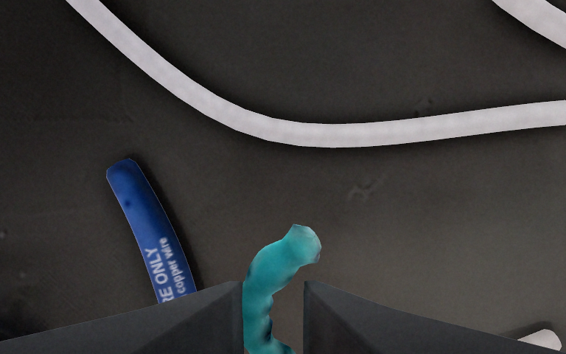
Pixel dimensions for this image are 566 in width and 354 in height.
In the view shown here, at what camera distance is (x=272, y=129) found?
124mm

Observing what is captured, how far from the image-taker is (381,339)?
2.9cm

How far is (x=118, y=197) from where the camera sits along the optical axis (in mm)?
131

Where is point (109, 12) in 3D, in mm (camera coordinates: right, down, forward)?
(-51, -48, 122)

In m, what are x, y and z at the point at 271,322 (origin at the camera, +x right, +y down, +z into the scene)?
(-0.002, 0.027, 0.078)

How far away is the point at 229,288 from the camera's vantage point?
0.202 feet

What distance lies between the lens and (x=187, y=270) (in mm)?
133

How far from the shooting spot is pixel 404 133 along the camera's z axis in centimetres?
12.1

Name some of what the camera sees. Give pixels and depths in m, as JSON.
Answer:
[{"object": "curved white pipe cleaner", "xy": [160, 71], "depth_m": 0.123}]

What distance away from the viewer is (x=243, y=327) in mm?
75

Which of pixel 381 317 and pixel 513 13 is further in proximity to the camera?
pixel 513 13

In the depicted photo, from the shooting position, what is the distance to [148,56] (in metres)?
0.122

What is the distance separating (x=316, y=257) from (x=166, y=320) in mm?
35

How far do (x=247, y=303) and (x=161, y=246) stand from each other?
65 mm

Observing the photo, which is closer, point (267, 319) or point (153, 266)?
point (267, 319)

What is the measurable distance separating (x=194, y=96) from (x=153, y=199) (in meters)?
0.035

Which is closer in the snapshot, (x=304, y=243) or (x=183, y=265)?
(x=304, y=243)
